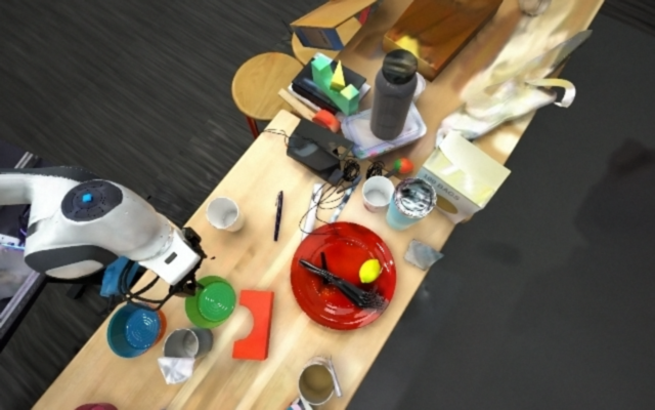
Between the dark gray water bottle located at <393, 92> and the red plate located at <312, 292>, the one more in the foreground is the dark gray water bottle.
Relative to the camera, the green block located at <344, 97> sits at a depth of 78.6 centimetres.
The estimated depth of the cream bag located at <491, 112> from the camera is 85.0 centimetres.
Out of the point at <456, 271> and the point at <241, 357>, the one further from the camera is the point at <456, 271>.
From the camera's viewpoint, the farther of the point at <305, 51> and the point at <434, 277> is the point at <434, 277>.
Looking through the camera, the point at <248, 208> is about 84.1 centimetres away.
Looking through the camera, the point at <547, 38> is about 96.6 centimetres away.
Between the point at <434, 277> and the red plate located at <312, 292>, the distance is 117.8 centimetres.
